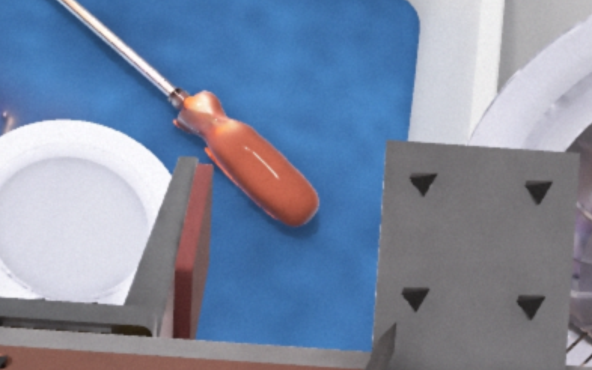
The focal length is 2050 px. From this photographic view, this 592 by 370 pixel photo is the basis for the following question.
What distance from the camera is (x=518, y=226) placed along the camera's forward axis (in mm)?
285

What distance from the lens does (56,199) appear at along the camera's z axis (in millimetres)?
1099

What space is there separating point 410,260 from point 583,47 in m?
0.255

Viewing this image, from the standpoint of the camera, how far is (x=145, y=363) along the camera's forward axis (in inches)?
11.50

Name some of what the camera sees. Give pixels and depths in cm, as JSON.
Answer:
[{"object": "screwdriver", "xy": [300, 200], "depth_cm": 113.4}]

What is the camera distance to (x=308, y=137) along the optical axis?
46.65 inches

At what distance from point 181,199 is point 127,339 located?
0.071 meters

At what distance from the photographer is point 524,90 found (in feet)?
1.740

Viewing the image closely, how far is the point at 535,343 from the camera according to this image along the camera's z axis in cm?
28.5

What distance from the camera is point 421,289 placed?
0.284 meters

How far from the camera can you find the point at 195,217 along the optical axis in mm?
361

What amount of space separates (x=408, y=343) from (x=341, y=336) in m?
0.846

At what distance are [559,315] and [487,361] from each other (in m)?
0.012

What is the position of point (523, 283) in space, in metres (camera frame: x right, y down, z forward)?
(0.032, 0.014, 0.285)

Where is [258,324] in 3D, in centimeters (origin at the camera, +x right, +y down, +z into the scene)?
(-2.0, 7.5, 111.8)
